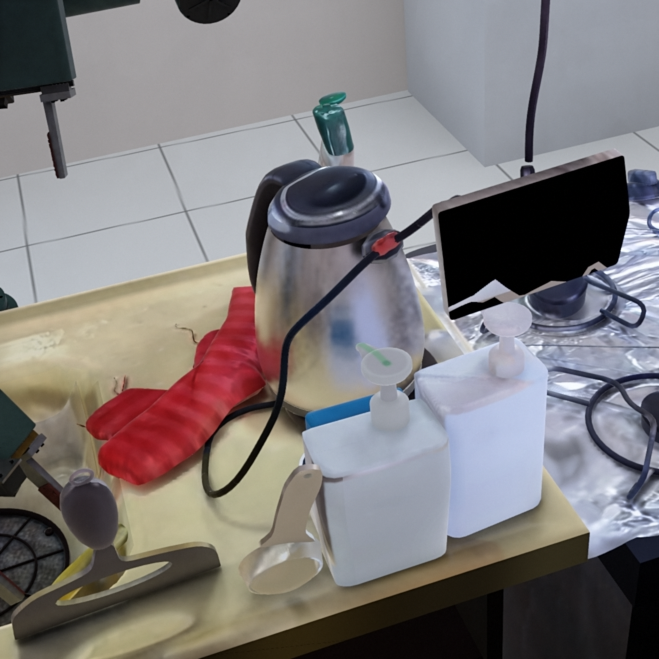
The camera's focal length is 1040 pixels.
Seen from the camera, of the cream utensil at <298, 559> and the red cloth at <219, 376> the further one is the red cloth.
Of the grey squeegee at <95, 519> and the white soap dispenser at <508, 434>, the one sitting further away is the white soap dispenser.
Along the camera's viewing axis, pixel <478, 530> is 828 mm out.
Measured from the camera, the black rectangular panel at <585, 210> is 623 mm away.
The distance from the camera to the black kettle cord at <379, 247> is 747 mm.
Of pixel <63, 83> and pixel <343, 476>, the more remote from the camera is pixel <63, 83>.
